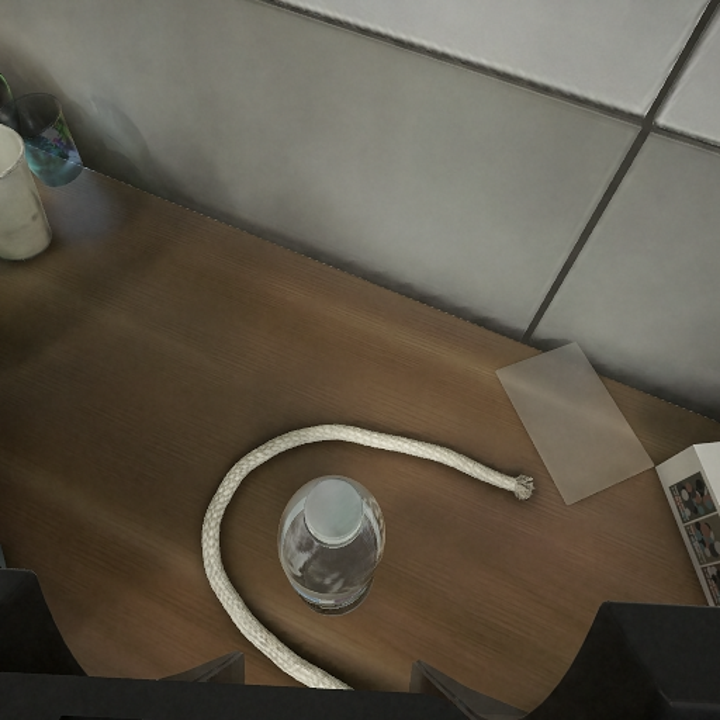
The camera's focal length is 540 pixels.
[request] Ranking the thick white rope seen at x=224, y=588 and the translucent flat sheet seen at x=575, y=397 by distance from the camera, which comes out farther?
[A] the thick white rope [B] the translucent flat sheet
[reply] [B]
[request] Which has the larger depth value, pixel x=540, y=591 or pixel x=436, y=428?
[A] pixel x=436, y=428 [B] pixel x=540, y=591
[reply] [A]
[request] Check whether the distance from the camera to pixel x=85, y=83 exceeds 99 cm.
[A] No [B] Yes
[reply] [A]
[request] what depth is pixel x=42, y=632 at
[A] 5.3 cm [B] 3.1 cm
[reply] [A]
[request] Am I right that pixel x=24, y=407 is closer to the camera than pixel x=243, y=589, or not?
[A] Yes [B] No
[reply] [B]
[request] how far away is pixel x=68, y=421 from the camera in this shot
[A] 26.5 cm [B] 14.6 cm [C] 8.0 cm [D] 48.1 cm
[reply] [D]
[request] What is the direct line distance between pixel x=243, y=589 and the thick white rope seen at x=224, y=588?
[reply] 1.8 cm
